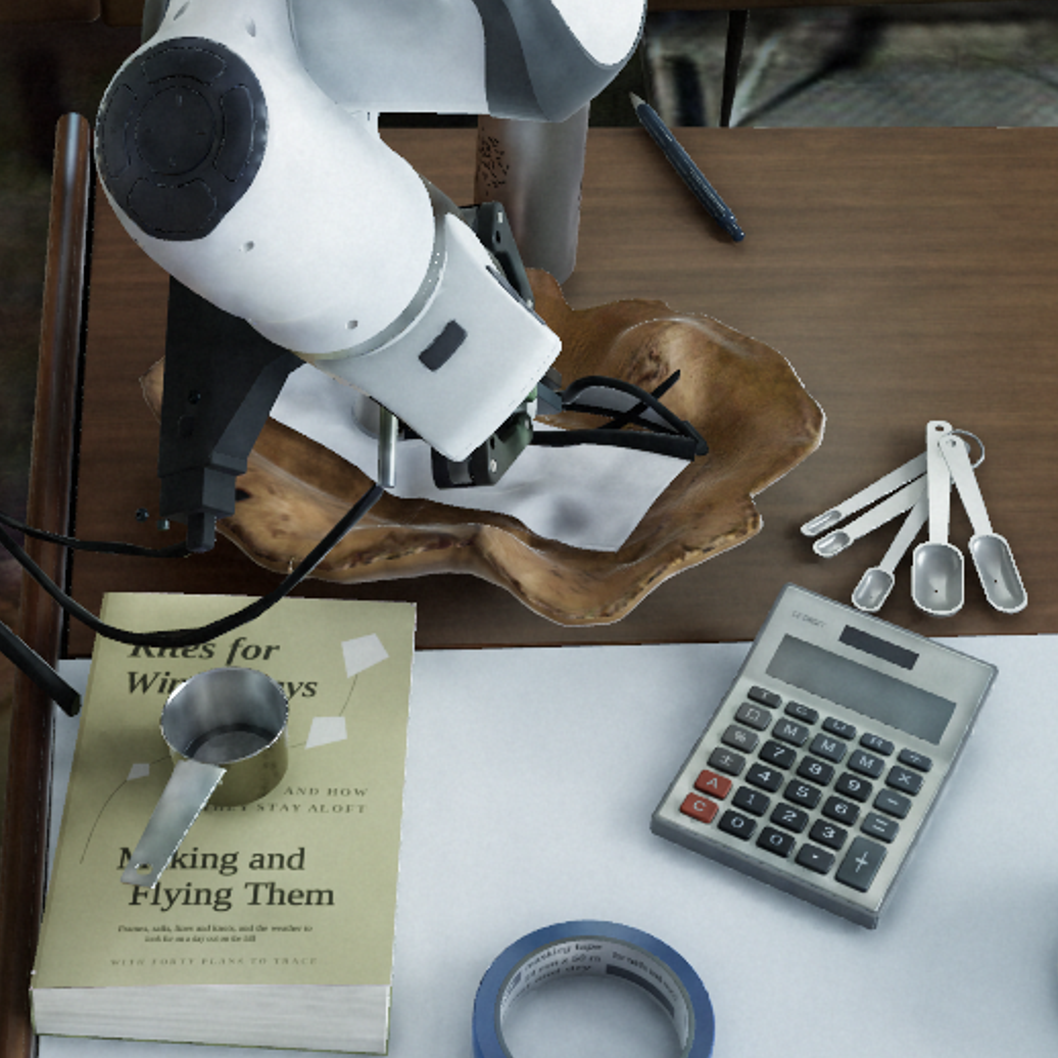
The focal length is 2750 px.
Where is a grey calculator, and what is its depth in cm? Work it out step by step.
Location: (836, 742)
Opposite edges: (719, 703), (941, 801)
Apparent size = √((941 − 719)² + (801 − 703)²) = 243 px
Physical size ≈ 10.5 cm
Depth = focal length × physical size ÷ apparent size = 2750 × 10.5 ÷ 243 = 118.8 cm
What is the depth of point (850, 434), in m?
1.38
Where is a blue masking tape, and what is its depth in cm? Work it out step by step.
Location: (501, 993)
Opposite edges: (472, 1022), (712, 1056)
Apparent size = √((712 − 472)² + (1056 − 1022)²) = 242 px
Physical size ≈ 9.4 cm
Depth = focal length × physical size ÷ apparent size = 2750 × 9.4 ÷ 242 = 106.8 cm
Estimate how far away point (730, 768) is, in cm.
118.2
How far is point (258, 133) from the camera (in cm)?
95.2
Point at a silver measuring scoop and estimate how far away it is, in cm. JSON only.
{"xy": [237, 762], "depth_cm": 110.0}
